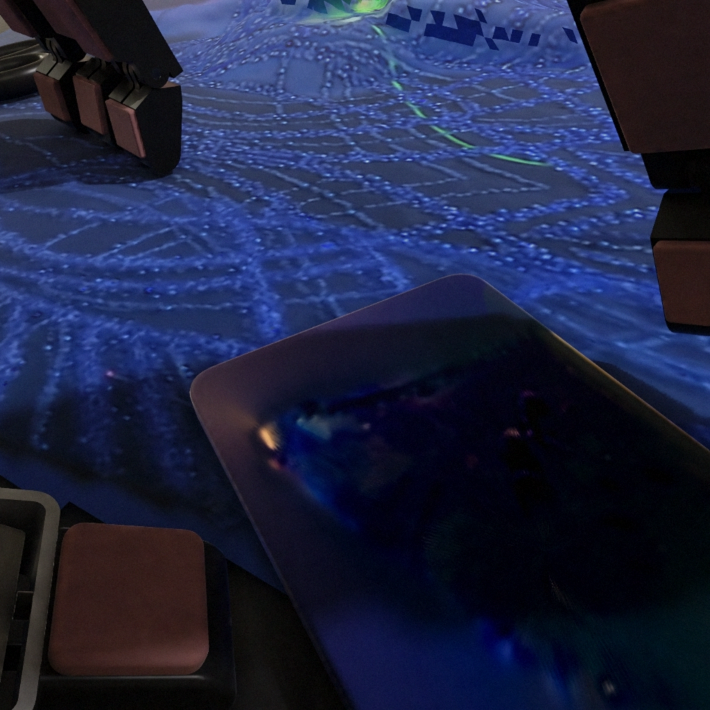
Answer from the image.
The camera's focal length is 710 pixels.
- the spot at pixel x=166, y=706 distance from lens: 10 cm.
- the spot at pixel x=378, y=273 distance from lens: 22 cm.
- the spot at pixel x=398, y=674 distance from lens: 11 cm.
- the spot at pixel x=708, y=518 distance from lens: 13 cm.
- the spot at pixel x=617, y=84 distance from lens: 12 cm.
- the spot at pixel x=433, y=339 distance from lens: 17 cm.
